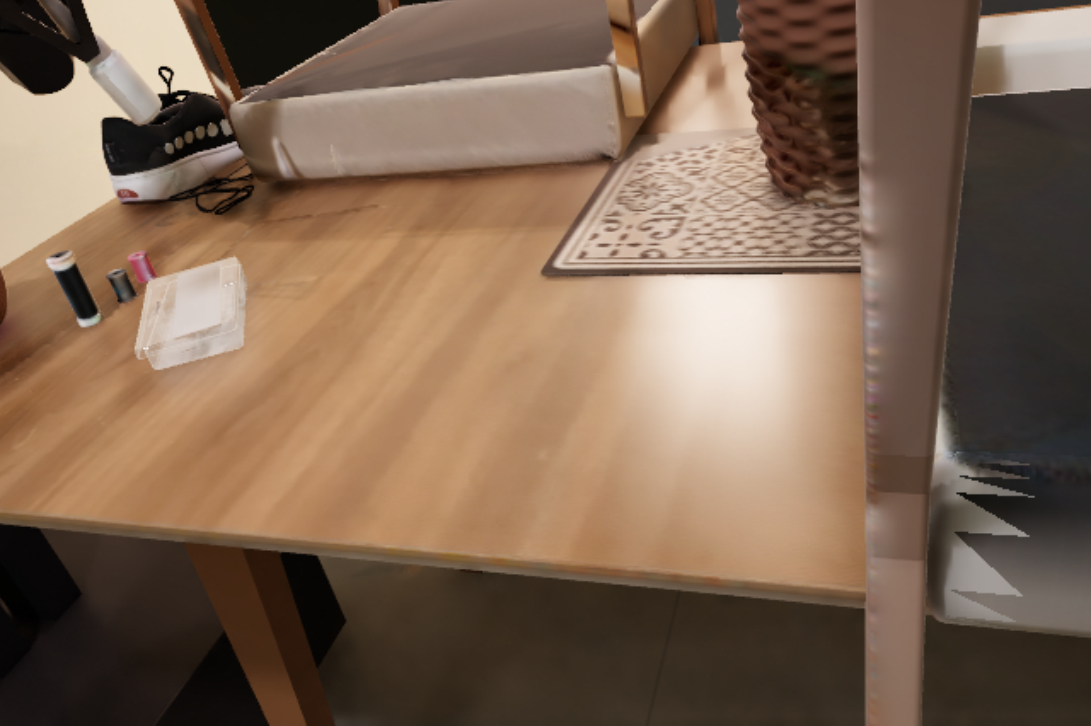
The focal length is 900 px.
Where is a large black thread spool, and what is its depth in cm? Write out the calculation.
Pixel: (79, 300)
Edge pixels: (57, 252), (93, 325)
Span in pixels = sqrt((93 - 57)**2 + (325 - 252)**2) = 81 px
Real span ~ 6.5 cm
Distance from the camera = focal length * real span / span in pixels = 900 * 6.5 / 81 = 72.2 cm
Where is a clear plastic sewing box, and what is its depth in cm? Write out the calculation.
Pixel: (212, 326)
Edge pixels: (138, 329), (245, 300)
Span in pixels = sqrt((245 - 138)**2 + (329 - 300)**2) = 111 px
Real span ~ 8.1 cm
Distance from the camera = focal length * real span / span in pixels = 900 * 8.1 / 111 = 65.7 cm
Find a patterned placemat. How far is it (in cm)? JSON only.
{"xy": [677, 203], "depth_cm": 75.0}
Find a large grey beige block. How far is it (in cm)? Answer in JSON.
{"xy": [445, 94], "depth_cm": 86.0}
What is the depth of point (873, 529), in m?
0.312
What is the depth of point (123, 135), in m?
0.966
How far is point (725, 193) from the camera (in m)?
0.750
